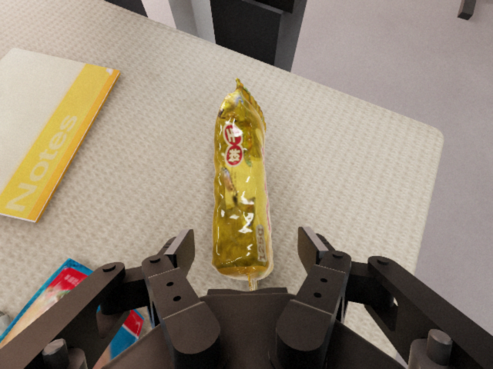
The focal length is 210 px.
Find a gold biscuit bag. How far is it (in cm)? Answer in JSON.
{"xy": [229, 249], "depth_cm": 15.7}
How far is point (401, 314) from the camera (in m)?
0.078
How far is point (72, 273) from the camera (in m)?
0.190
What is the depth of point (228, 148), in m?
0.185
